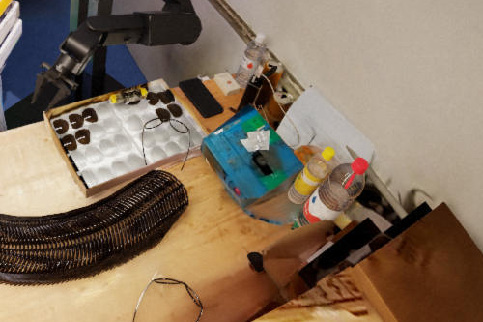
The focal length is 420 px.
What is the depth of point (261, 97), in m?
1.419
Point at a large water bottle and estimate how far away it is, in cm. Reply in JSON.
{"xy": [329, 197], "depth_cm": 104.1}
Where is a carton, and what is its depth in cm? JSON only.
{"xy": [427, 249], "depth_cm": 82.6}
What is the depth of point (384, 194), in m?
1.157
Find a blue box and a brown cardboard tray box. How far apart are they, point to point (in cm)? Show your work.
Blue box: at (239, 162), depth: about 114.9 cm
Brown cardboard tray box: at (50, 114), depth: about 115.1 cm
Offset in the image plane: about 57.0 cm
Depth offset = 115.1 - 114.9 = 0.2 cm
Distance = sqrt(offset in the image plane^2 + depth offset^2) = sqrt(57.0^2 + 0.2^2) = 57.0 cm
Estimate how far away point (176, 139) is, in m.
1.247
